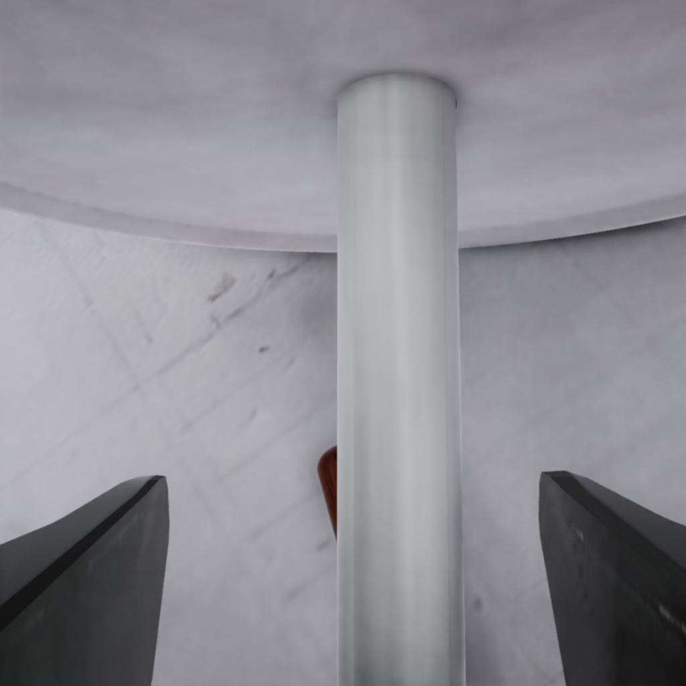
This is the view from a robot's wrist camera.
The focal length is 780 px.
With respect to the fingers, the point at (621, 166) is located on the right.
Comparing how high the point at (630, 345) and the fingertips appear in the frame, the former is higher.
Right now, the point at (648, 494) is 4 inches from the gripper tips.
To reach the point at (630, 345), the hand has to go right.
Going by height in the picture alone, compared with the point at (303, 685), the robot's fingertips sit higher.
